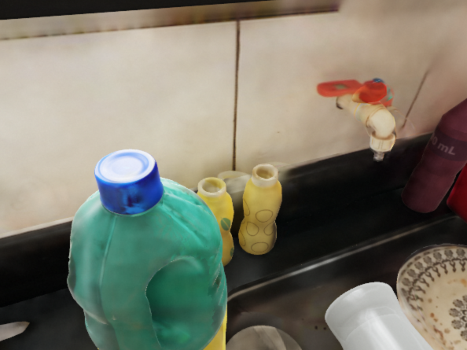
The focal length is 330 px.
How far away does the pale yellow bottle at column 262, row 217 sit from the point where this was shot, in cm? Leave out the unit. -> 44.0
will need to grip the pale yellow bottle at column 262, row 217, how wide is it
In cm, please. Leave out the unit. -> 4.7
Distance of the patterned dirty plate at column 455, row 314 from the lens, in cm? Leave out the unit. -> 53.1
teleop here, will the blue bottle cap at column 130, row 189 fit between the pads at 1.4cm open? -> No
